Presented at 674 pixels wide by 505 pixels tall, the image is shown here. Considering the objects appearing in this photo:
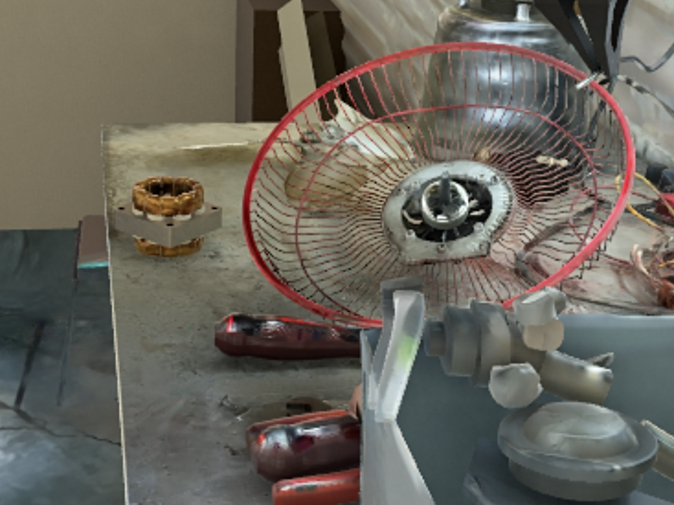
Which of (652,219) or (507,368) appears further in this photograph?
(652,219)

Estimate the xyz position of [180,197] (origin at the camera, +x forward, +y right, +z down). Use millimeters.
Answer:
(920, -117, -41)

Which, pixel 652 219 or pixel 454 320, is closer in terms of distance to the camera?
pixel 454 320

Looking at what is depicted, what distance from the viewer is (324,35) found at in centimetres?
259.3

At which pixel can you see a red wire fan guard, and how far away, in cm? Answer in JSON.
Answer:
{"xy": [439, 228], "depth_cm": 90.0}

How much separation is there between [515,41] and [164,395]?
53.3 cm

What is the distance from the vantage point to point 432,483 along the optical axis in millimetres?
565

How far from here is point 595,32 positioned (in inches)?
30.03

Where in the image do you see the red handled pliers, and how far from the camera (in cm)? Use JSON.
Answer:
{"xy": [300, 498], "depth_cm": 62.6}

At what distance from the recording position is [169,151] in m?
1.175

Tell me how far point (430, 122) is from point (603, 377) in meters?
0.681

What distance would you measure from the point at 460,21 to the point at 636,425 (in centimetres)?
69.9

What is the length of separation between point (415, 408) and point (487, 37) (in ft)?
2.070

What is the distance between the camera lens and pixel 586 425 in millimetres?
482

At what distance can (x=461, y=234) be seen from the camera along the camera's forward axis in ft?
2.963

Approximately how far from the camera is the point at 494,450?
0.514 metres

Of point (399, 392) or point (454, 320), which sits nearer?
point (399, 392)

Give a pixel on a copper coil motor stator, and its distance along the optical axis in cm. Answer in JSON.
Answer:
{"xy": [175, 202], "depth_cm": 91.8}

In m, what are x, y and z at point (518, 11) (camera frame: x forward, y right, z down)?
(1.132, 0.167, -0.221)

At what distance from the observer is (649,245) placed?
39.72 inches
